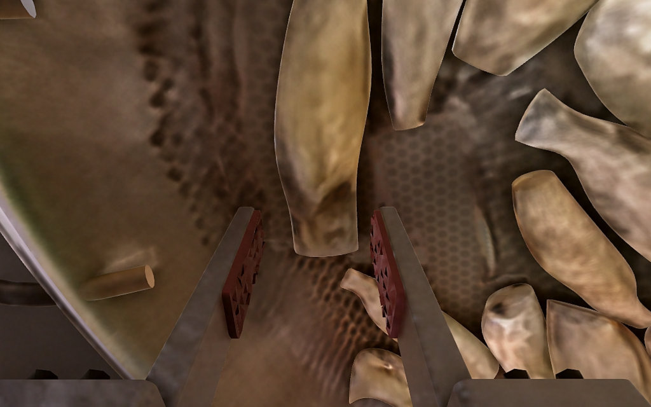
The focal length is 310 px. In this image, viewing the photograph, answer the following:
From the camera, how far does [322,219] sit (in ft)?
0.411

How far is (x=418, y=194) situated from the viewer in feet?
0.456

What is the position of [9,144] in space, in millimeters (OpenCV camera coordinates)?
(-80, -15, 80)

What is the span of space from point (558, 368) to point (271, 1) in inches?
7.09

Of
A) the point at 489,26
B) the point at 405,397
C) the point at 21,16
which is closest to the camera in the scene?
the point at 21,16

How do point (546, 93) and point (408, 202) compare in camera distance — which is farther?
point (408, 202)

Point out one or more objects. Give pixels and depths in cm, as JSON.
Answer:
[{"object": "food", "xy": [339, 48], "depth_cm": 9.7}]

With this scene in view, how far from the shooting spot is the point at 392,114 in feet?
0.376

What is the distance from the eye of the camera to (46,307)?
157 mm

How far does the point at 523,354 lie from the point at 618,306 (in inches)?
1.65

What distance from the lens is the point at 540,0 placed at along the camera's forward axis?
0.269 feet

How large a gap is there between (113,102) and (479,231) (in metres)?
0.146

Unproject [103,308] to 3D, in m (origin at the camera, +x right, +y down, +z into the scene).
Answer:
(-0.077, 0.036, 0.110)

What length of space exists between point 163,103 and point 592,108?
142 millimetres

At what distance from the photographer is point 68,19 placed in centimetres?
7.7

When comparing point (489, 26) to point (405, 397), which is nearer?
point (489, 26)

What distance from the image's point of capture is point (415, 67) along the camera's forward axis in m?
0.101

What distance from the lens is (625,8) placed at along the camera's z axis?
7.6 centimetres
